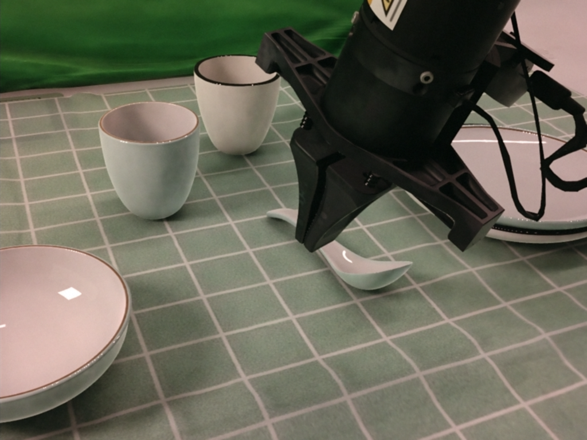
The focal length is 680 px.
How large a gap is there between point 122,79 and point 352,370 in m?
0.477

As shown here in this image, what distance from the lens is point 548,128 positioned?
0.706 m

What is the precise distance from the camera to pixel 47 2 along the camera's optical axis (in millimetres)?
680

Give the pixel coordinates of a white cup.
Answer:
(245,122)

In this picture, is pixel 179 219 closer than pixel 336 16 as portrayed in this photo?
Yes

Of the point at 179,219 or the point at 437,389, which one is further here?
the point at 179,219

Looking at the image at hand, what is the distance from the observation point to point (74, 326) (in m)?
0.403

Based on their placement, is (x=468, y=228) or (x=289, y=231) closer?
(x=468, y=228)

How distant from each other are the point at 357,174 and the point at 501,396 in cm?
16.8

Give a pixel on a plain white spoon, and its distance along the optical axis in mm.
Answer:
[353, 264], 480 mm

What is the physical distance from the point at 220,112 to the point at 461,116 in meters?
0.306

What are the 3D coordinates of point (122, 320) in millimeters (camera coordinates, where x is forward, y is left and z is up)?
(361, 91, -54)

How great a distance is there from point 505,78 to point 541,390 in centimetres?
18.4

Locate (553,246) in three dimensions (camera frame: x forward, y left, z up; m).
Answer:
(0.523, -0.200, -0.020)

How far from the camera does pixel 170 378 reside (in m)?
0.387

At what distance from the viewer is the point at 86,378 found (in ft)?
1.109

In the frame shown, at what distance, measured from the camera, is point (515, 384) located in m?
0.398

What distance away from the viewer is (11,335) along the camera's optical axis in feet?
1.308

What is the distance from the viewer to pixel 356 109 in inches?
11.43
